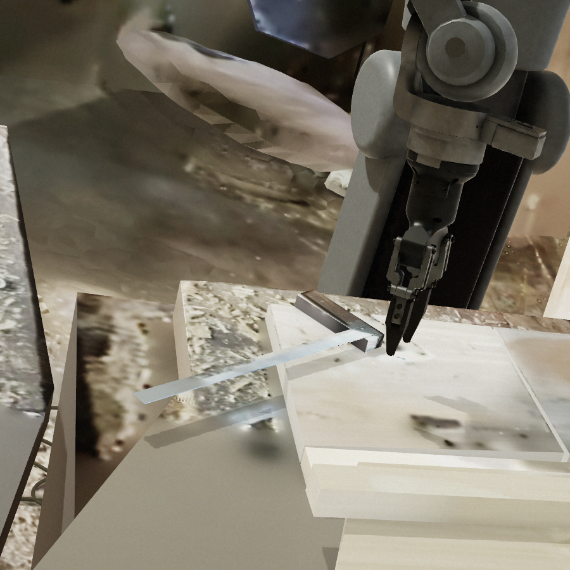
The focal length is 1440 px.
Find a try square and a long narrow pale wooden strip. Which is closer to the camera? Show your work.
Try square: at (367, 341), depth ≈ 152.4 cm
Long narrow pale wooden strip: at (334, 494), depth ≈ 121.9 cm
Depths: 121.9 < 152.4
Closer: long narrow pale wooden strip
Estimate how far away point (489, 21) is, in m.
1.330
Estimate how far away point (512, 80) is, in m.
1.856
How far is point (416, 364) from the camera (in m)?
1.532
